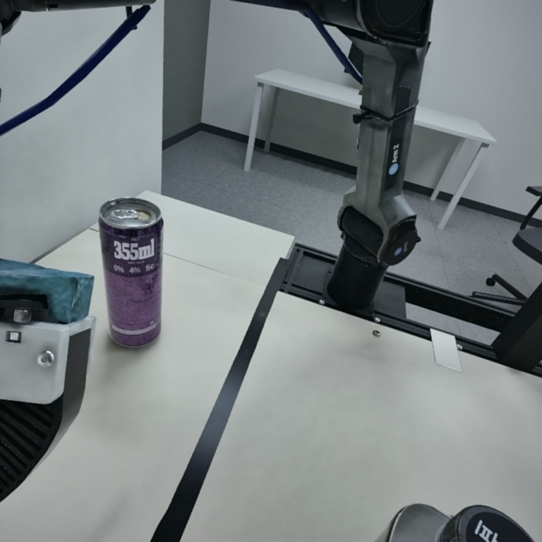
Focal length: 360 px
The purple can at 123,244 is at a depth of 31.5 cm.
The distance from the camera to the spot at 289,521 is 29.4 cm.
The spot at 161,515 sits 28.0 cm from the camera.
